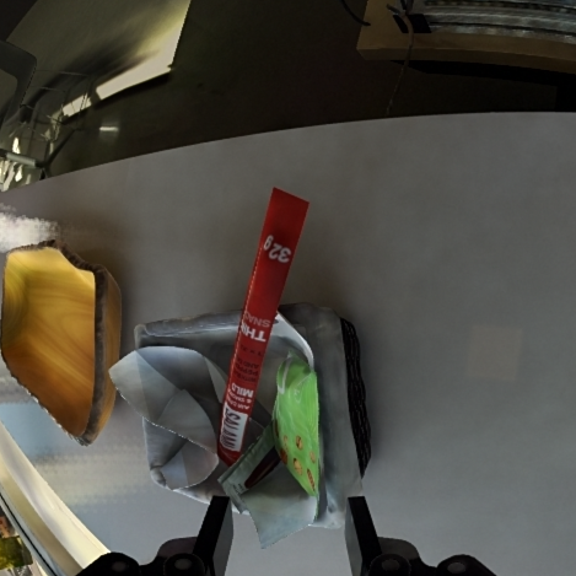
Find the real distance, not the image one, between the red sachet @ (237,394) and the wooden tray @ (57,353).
The distance is about 47.4 cm.

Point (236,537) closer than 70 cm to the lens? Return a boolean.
True

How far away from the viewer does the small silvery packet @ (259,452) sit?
Somewhere near 25.6 cm.

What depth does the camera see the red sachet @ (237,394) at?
That's 25.5 cm.

